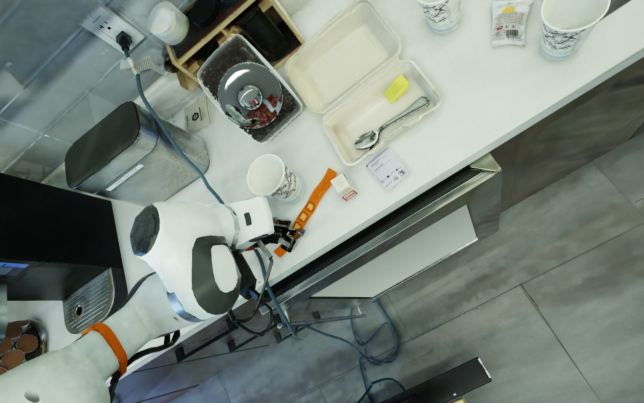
1. What's the range from the camera to the short white cylinder located at <175, 26> in m? Format: JSON
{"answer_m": 0.777}
2. Looking at this photo, is the spot at <175, 217> farther from the camera than the sachet located at <503, 16>? Format: JSON
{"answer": false}
3. Tell me: the silver spoon located at <363, 140> or the spot at <550, 212>, which is nearer the camera? Format: JSON
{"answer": "silver spoon located at <363, 140>"}
4. Is the spot at <342, 134> in excess of 0.4 metres from the lens? Format: JSON
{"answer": true}
5. am i right that the spot at <426, 73> is further from camera than the spot at <262, 236>
Format: JSON
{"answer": true}
6. Work out how far the spot at <264, 50> is from the camera's viewpoint. (Unit: m) Format: JSON
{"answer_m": 0.898}
7. Camera distance of the spot at <383, 79> in m? Format: JSON
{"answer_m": 0.764}
